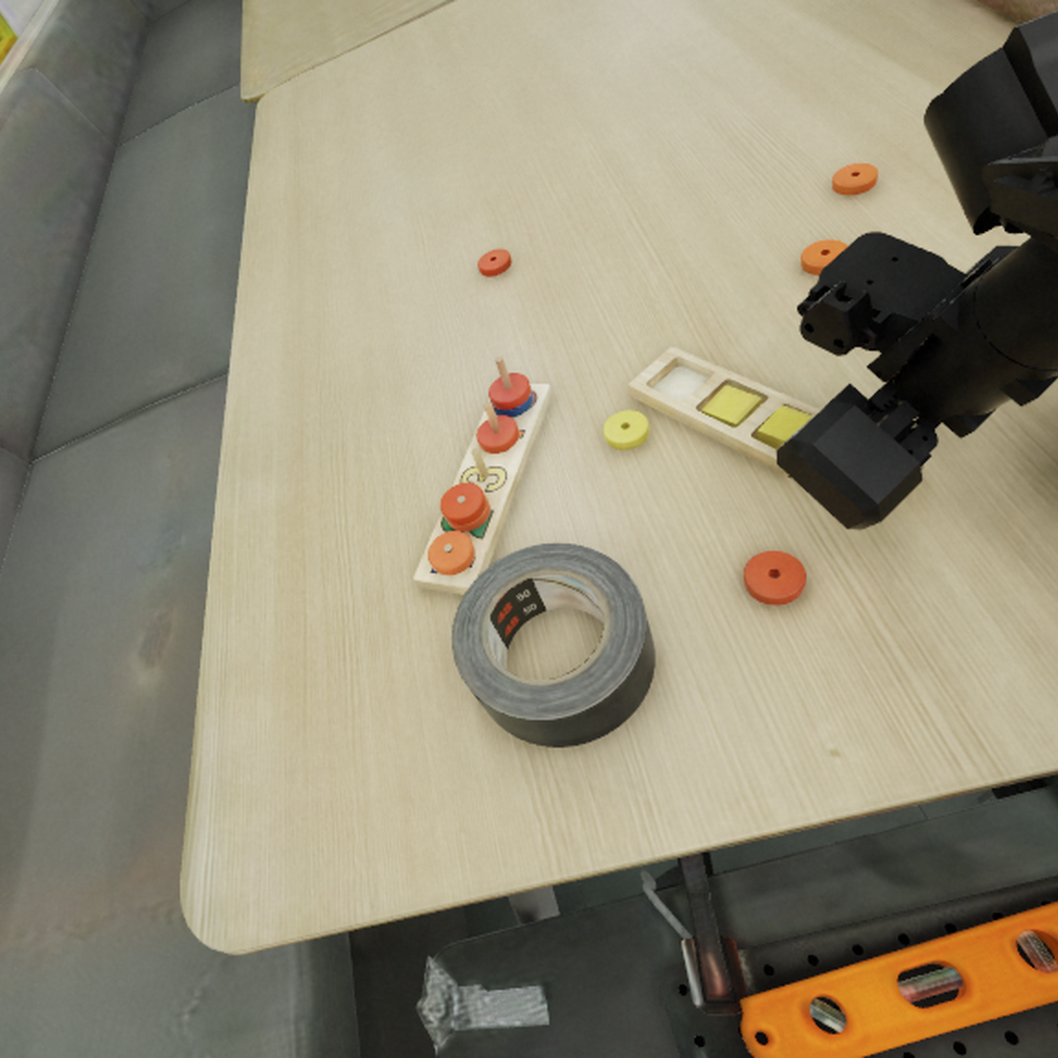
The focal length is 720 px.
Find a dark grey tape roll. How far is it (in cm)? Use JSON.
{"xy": [596, 689], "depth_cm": 42.4}
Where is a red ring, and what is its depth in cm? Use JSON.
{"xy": [790, 566], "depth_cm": 46.6}
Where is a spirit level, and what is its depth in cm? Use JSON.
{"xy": [987, 946], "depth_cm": 38.0}
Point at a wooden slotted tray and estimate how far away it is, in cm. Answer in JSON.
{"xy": [673, 382], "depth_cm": 60.4}
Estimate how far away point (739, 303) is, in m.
0.63
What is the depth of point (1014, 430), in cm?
47.9
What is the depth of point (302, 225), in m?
1.02
